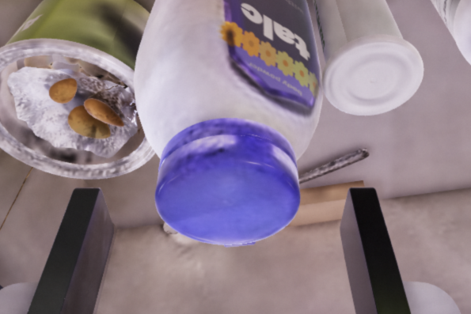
[request] Give the horizontal offset in the image from the fingertips to the metal utensil at <356, 155>. In millimeters, please. Answer in JSON. Positive means right.
[reply] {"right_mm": 79}
[request] Forward gap along the gripper's axis between gripper tips and the metal utensil at <356, 155>, in millimeters? Answer in JSON.
[reply] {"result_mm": 123}
[request] Say which of the almond at <97, 112> and the spot at <264, 87> is closer to the gripper's fingertips. Answer in JSON.
[reply] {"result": "spot at <264, 87>"}
[request] How far laterally do the gripper fingers have to travel to be aligned with the spot at <70, 157>, in millimeters? Answer in JSON. Positive means right.
[reply] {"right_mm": -87}
[request] Determine the axial distance between the fingertips and the spot at <70, 157>. In millimeters, please. Answer in JSON.
[reply] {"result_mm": 75}
